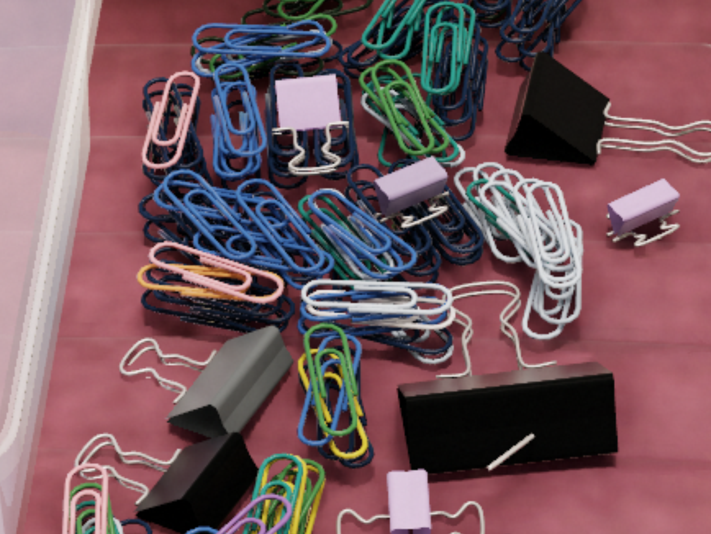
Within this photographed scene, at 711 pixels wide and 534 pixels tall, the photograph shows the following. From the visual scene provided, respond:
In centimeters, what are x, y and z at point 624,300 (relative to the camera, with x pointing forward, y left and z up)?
(64.9, -5.3, -0.7)

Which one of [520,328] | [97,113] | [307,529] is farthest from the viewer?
[97,113]

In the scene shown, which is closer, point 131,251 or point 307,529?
point 307,529

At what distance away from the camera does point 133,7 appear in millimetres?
721

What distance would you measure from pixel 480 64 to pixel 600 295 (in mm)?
69

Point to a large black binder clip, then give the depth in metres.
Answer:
(529, 433), 0.613 metres

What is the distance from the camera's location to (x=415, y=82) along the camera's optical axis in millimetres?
679

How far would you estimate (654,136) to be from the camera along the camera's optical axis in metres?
0.69

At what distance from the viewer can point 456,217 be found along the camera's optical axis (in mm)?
658

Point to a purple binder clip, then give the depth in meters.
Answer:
(295,107), 0.675 meters

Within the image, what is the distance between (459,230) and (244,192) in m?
0.05

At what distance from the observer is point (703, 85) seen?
0.69 meters

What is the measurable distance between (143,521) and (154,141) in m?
0.10

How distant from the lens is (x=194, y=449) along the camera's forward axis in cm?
61.8

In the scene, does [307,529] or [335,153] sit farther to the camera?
[335,153]

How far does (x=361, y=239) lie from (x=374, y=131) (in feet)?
0.14

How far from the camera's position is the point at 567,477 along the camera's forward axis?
0.62 metres

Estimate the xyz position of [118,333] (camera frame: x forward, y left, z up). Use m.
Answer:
(0.653, 0.047, -0.013)

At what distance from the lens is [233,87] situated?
69.0 centimetres
